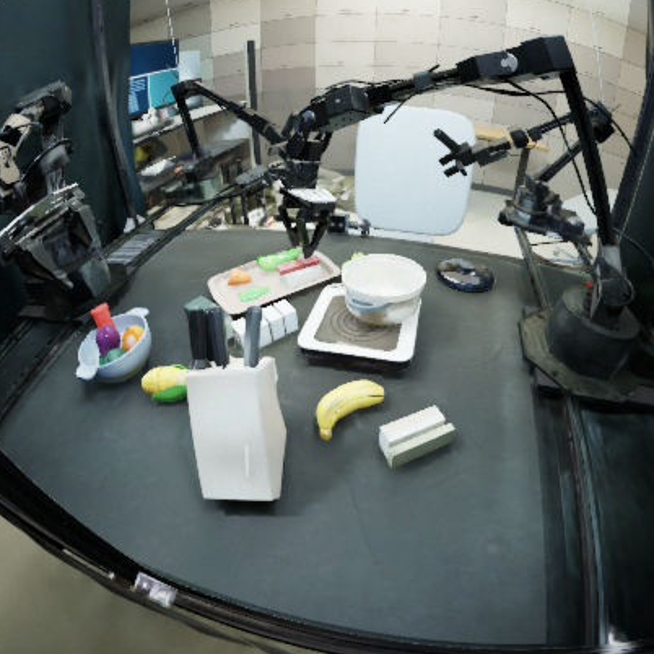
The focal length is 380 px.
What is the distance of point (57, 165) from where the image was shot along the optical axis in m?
0.335

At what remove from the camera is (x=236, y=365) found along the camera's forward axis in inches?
13.29

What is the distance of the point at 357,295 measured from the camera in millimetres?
483

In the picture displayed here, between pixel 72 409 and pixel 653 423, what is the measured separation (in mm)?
859

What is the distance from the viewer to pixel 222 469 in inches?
12.76

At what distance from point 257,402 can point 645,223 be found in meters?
0.704

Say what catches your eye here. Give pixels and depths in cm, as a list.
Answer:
- round container (371, 275): 57.3 cm
- dark round kitchenware (469, 277): 64.5 cm
- white kitchen appliance (334, 324): 52.0 cm

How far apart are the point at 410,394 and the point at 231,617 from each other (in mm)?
327

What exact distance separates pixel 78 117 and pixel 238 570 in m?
0.996

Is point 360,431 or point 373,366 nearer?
point 360,431

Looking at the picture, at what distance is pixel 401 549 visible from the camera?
303mm

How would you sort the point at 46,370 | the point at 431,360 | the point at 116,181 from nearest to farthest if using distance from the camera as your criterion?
1. the point at 431,360
2. the point at 46,370
3. the point at 116,181

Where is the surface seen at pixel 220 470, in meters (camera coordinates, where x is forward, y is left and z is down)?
(0.324, 0.103, 0.130)

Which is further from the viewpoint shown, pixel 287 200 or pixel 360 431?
pixel 287 200

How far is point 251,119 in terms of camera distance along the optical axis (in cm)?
91.0

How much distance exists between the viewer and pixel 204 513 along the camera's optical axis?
34.6cm

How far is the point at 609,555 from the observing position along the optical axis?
25.5 centimetres

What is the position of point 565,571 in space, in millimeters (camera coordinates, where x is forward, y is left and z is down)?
(255, -228, 234)
